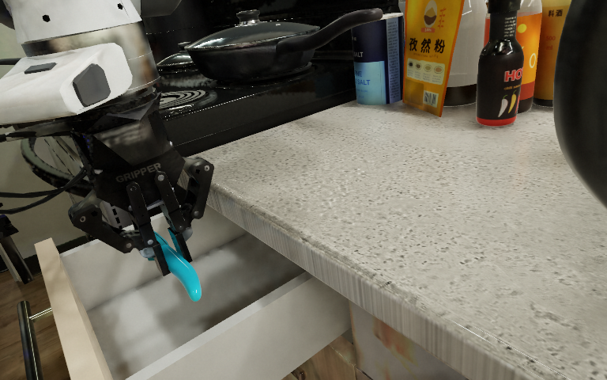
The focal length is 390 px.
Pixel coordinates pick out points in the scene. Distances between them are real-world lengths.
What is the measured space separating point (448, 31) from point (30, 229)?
2089mm

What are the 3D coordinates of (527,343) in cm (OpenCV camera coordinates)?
(11.5, 7.9, 20.2)

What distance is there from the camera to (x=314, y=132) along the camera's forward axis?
0.582 meters

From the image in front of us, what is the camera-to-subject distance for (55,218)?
1961 millimetres

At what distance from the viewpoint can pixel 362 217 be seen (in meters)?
0.340

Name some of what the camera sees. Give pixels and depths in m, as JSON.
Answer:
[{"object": "orange yellow powder packet", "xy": [421, 92], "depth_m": 0.594}, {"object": "glass lid", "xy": [261, 32], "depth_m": 0.682}, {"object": "small dark bottle", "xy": [492, 96], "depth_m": 0.478}, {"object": "cyan knife", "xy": [180, 264], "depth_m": 0.388}, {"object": "black frying pan", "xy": [270, 55], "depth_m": 0.677}]

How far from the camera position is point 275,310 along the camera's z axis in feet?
1.143

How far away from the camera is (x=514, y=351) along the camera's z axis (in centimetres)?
19.9

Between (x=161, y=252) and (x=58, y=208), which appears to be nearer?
(x=161, y=252)

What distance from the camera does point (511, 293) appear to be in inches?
9.25

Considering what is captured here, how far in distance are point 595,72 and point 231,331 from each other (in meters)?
0.293

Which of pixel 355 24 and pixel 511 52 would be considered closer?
pixel 511 52

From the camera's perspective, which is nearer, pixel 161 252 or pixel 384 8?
pixel 161 252

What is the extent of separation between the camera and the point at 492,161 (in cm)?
40.5

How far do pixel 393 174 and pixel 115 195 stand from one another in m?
0.266

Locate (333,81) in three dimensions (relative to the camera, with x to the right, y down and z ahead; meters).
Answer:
(0.053, -0.194, 0.705)

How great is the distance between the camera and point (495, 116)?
1.597ft

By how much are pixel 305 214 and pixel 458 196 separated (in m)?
0.136
